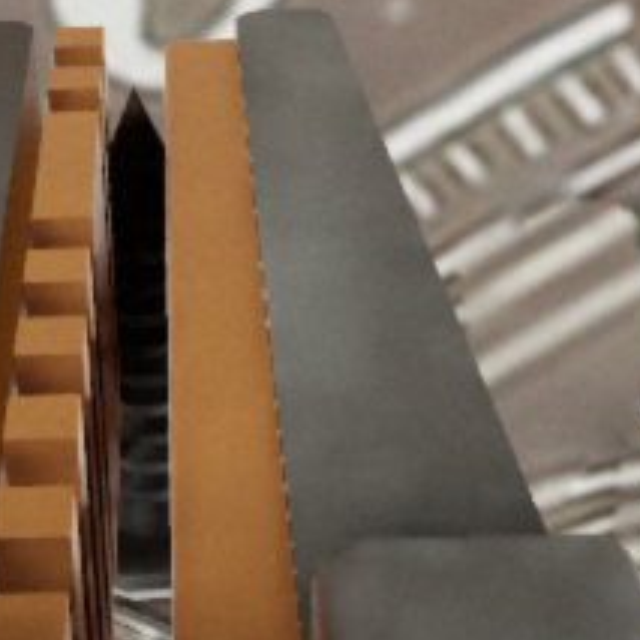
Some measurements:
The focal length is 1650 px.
Prompt: depth check: pixel x=614, y=410 vs pixel x=569, y=551, which is farther
Response: pixel x=614, y=410

Prompt: depth check: pixel x=238, y=1 vs pixel x=289, y=617, which is farther
Response: pixel x=238, y=1

Prompt: depth check: pixel x=184, y=52 vs pixel x=599, y=163, which is farther
Response: pixel x=599, y=163

Prompt: Pixel x=184, y=52 from pixel x=512, y=136, distance?
Response: around 61mm

Prompt: how far away is pixel x=512, y=136 from the camera in this shot
Response: around 125mm

Prompt: If you measured straight from pixel x=238, y=1 to pixel x=289, y=617 with a ruler, what would you get?
Response: around 86mm

